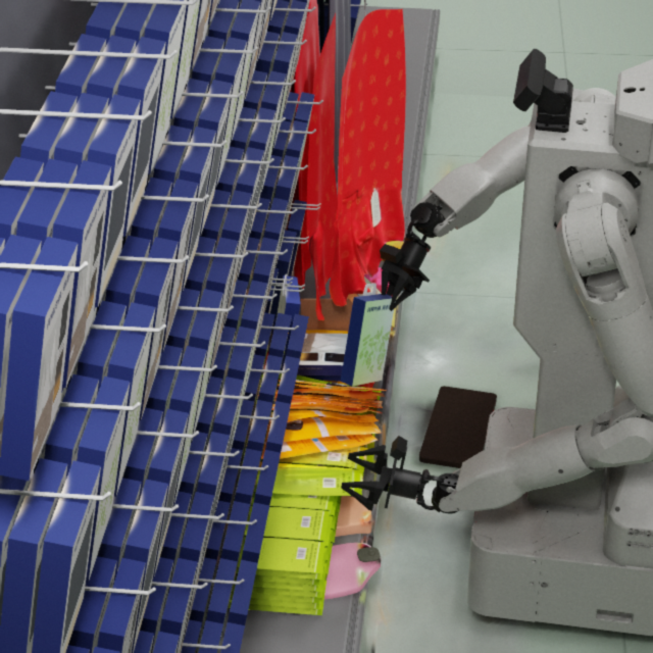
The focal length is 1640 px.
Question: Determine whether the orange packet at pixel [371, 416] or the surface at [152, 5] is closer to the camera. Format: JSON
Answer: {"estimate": "surface at [152, 5]"}

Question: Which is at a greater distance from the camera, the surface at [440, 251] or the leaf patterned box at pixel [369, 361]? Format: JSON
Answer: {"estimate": "surface at [440, 251]"}

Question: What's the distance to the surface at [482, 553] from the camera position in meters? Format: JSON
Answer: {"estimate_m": 3.43}

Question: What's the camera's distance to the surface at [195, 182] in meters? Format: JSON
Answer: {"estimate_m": 2.26}

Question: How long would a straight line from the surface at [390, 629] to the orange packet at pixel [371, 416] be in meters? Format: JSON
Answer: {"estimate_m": 0.48}

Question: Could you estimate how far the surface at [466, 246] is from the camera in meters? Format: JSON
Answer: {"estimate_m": 4.85}

